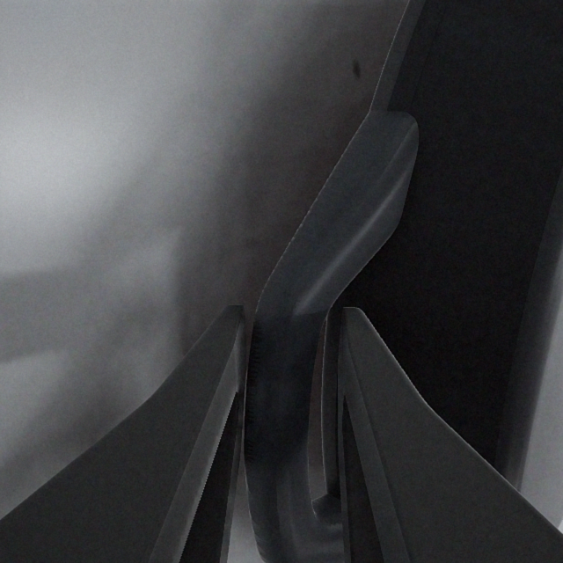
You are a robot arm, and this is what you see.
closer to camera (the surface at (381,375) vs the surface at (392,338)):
The surface at (381,375).
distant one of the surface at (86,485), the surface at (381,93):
The surface at (381,93).
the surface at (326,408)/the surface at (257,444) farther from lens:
The surface at (326,408).
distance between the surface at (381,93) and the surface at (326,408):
60 millimeters.
